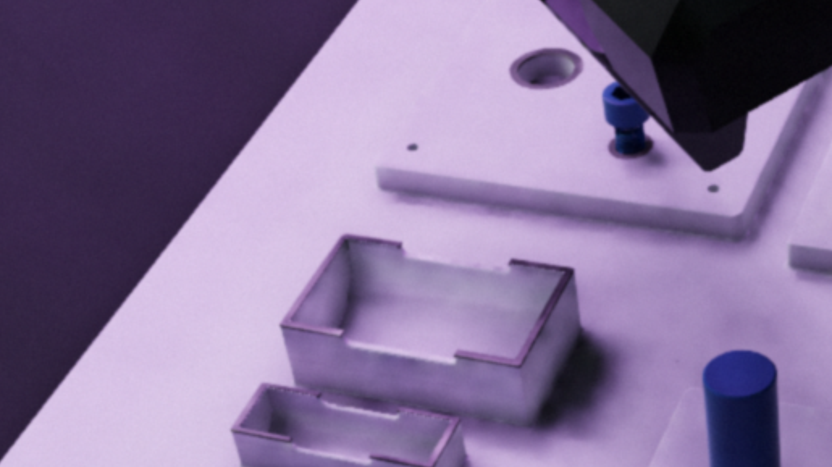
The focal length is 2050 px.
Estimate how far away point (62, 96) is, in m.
0.657
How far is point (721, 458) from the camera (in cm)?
45.2
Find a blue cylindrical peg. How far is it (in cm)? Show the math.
Position in the image: (726, 399)
Edges: (707, 436), (779, 431)
Size in pixels = sqrt((779 - 707)^2 + (436 - 431)^2) = 72 px
Real size: about 1.6 cm
Distance from the camera = focal length * real size / size in pixels = 2050 * 1.6 / 72 = 45.6 cm
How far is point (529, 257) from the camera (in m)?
0.560
